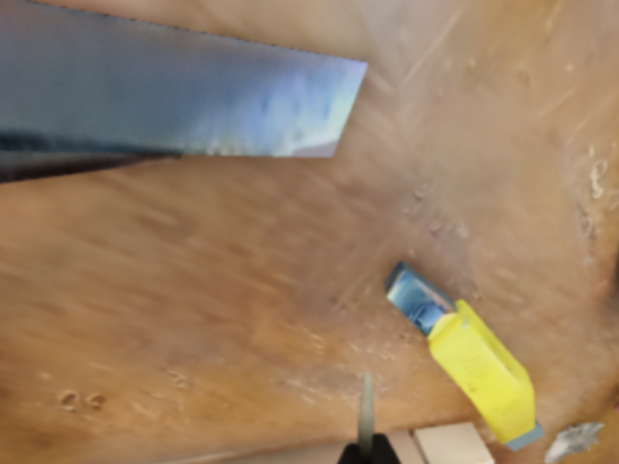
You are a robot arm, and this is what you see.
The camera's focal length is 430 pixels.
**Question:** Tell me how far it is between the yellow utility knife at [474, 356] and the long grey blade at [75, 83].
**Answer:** 7.4 inches

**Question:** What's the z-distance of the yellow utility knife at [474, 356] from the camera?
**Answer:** 7.9 inches

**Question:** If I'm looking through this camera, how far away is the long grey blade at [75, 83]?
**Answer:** 5.2 inches

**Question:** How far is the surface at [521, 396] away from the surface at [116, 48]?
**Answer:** 9.5 inches

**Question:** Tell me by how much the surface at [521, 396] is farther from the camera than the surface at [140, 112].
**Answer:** 3.5 inches

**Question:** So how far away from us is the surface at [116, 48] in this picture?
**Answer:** 5.1 inches

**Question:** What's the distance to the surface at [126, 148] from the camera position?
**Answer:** 5.5 inches

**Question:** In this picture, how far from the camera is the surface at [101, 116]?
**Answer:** 5.3 inches

